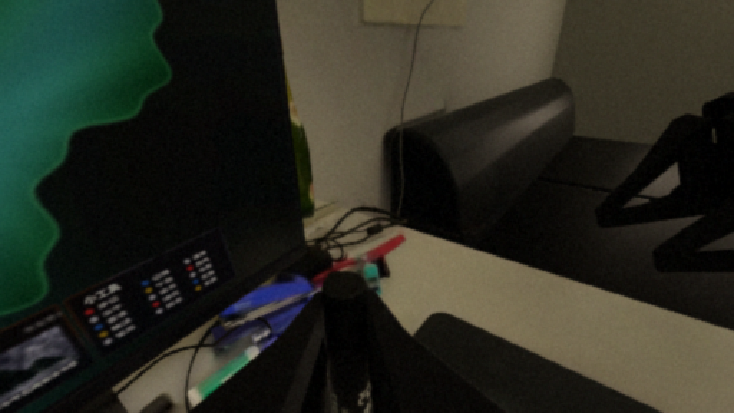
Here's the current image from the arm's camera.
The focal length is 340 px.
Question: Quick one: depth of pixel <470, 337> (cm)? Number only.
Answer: 37.5

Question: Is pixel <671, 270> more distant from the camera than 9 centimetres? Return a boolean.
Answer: true

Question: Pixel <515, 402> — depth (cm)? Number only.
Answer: 30.7

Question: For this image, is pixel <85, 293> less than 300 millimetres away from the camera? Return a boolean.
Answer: true

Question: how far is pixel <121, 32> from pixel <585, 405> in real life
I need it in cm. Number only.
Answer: 45.3

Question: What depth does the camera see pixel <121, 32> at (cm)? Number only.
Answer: 19.4

